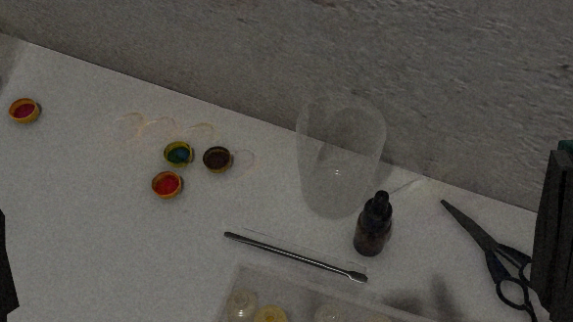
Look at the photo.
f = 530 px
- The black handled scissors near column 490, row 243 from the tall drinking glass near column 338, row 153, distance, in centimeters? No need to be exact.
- about 16 centimeters
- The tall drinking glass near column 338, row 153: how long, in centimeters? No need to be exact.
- about 11 centimeters
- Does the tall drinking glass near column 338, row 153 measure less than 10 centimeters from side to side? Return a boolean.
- true
